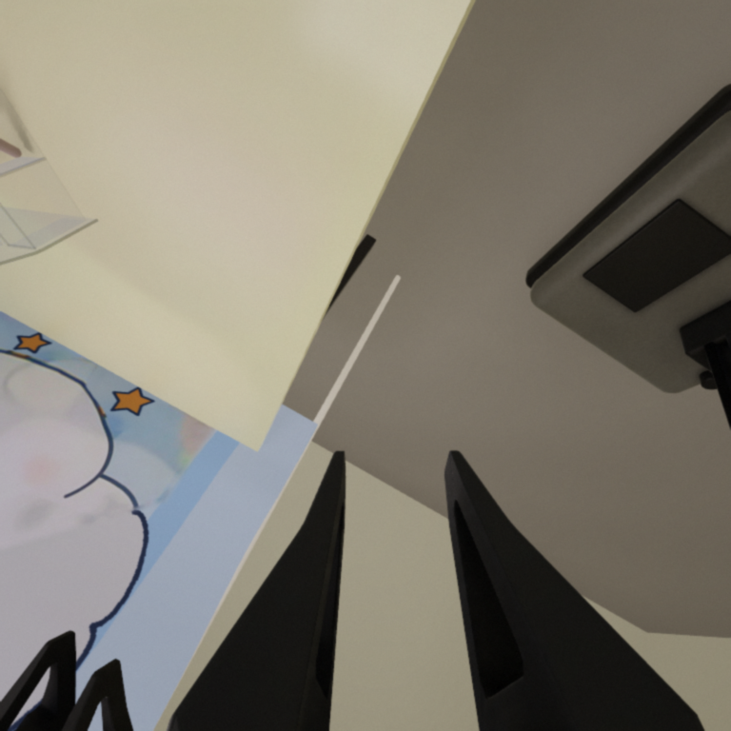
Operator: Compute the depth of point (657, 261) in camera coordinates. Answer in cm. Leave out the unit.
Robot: 71.9
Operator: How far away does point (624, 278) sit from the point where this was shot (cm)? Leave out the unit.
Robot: 76.3
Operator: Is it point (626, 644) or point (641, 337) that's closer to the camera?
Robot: point (626, 644)
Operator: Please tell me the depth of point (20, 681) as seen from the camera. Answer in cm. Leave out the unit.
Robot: 19.6
